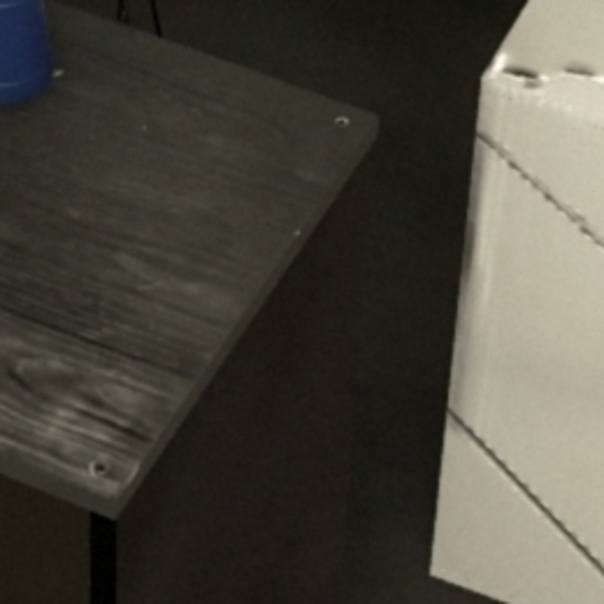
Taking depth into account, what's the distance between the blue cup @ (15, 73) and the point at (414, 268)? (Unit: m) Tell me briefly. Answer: I get 1.03 m.
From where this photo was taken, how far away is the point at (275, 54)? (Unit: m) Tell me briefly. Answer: The camera is 3.46 m from the point at (275, 54).
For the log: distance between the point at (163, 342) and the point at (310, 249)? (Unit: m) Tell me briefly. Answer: It's about 0.16 m.
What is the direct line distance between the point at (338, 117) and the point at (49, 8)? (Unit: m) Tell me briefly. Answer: Close to 0.23 m.
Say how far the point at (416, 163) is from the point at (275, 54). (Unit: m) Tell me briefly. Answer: Looks like 0.21 m.
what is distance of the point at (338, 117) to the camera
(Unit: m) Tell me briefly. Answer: Close to 2.30 m.
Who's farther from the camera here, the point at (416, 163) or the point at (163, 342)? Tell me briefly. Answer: I'd go with the point at (416, 163).
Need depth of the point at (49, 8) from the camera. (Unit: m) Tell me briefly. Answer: 2.36 m.
